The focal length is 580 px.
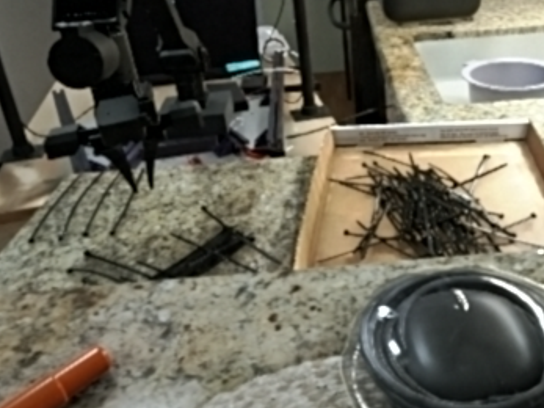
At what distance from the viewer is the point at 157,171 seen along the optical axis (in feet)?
3.203

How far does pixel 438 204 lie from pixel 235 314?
1.255 ft

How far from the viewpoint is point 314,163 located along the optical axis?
927 mm

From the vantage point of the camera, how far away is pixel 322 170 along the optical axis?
0.853m

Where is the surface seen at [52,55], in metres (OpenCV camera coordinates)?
(-0.226, -0.157, 0.642)

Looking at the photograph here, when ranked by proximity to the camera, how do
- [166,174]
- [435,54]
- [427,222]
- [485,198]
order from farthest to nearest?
[435,54]
[166,174]
[485,198]
[427,222]

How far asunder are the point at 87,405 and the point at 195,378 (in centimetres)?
6.8

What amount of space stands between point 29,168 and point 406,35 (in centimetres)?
97.8

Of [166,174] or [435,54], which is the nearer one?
[166,174]

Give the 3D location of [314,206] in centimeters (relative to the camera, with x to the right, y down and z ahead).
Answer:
(5.7, 0.2, 77.2)

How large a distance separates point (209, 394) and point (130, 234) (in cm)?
45.3

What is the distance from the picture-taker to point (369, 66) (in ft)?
6.985

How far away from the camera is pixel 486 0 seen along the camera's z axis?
1.821m

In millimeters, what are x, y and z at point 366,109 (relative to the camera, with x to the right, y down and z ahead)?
(365, -368, 2215)

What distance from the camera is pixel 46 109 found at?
1.609m

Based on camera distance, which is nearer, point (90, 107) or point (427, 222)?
point (427, 222)

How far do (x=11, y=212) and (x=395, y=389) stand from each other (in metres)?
0.945

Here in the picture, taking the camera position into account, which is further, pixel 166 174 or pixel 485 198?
pixel 166 174

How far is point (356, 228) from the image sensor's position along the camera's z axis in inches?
29.33

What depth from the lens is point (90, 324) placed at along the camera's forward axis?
0.476 meters

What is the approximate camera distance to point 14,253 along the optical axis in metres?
0.815

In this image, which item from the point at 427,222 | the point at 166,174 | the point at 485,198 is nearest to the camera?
the point at 427,222

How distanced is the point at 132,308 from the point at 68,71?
0.963 ft
